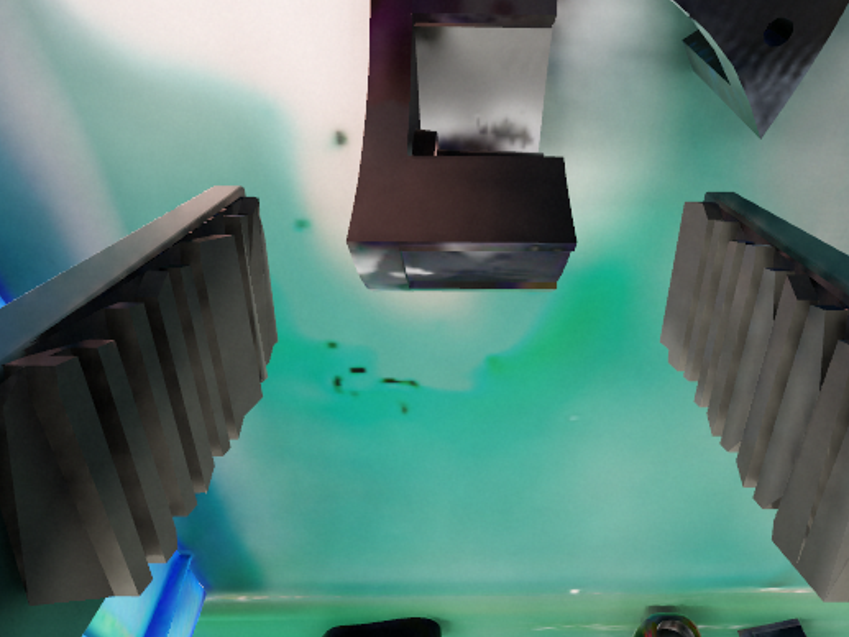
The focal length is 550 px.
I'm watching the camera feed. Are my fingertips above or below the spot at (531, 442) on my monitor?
Above

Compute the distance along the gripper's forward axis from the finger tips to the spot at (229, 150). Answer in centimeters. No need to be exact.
About 8 centimeters

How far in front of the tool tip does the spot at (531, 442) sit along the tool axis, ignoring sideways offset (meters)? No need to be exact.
About 0.11 meters

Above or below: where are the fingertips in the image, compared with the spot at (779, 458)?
Above

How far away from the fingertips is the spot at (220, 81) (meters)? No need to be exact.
About 0.10 meters

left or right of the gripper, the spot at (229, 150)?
Left

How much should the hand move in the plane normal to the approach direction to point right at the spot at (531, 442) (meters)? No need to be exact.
Right: 0.03 meters, then down: 0.13 meters

